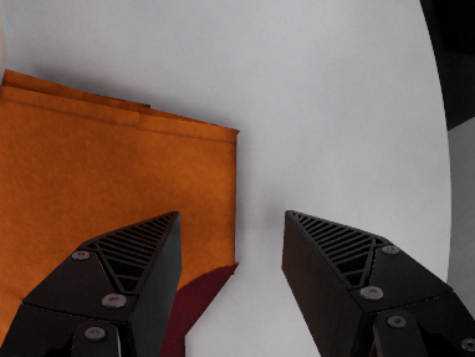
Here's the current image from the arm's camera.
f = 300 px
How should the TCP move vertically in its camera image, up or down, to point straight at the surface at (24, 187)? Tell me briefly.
Up.

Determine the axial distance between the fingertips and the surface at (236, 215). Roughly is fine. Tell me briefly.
Close to 0.04 meters.

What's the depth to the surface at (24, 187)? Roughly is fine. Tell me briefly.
The camera is 0.13 meters from the surface at (24, 187).

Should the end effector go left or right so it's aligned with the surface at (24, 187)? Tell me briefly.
From what I can see, left.

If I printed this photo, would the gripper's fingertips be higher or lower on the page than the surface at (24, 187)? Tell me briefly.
In the photo, the gripper's fingertips appear lower than the surface at (24, 187).

